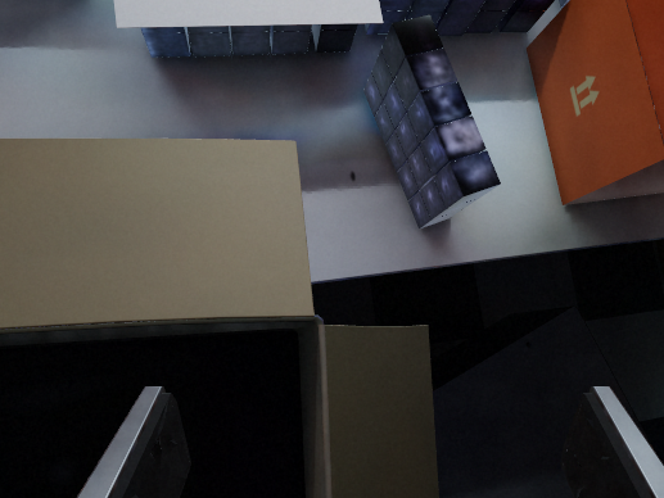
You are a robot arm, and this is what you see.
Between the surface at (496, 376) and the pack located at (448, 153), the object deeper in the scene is the surface at (496, 376).
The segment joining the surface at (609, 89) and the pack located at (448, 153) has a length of 8.6 inches.
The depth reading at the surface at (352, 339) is 13.7 inches.
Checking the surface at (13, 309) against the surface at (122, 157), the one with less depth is the surface at (13, 309).
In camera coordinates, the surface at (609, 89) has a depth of 20.4 inches.
